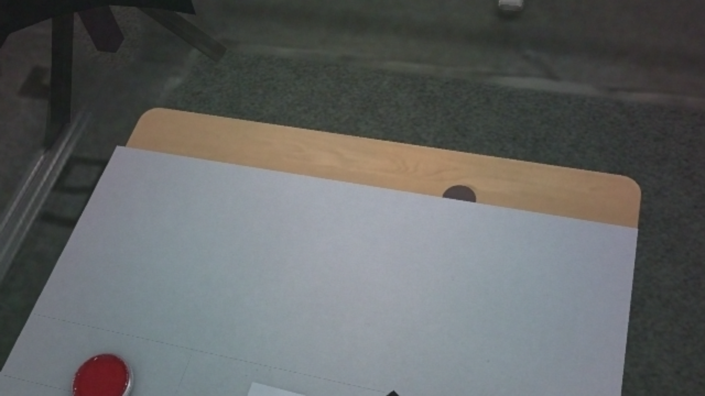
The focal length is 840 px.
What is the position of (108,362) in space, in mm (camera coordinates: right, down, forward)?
(-324, 219, 1117)

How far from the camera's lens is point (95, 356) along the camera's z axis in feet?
3.674

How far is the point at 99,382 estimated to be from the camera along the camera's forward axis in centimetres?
110.3

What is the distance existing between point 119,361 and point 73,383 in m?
0.064

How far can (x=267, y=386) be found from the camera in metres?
1.084

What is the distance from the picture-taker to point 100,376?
110.7cm

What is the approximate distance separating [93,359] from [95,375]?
0.023 m

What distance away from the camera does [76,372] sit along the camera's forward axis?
1111mm

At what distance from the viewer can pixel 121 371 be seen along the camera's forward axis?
1.108m

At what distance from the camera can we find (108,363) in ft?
3.663

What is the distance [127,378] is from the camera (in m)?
1.097

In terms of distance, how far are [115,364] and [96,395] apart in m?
0.046

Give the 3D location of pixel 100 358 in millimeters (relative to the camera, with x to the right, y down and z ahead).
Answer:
(-335, 213, 1121)

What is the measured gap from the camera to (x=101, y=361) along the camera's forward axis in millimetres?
1120

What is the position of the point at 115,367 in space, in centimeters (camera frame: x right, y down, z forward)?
(-31.3, 22.5, 111.2)
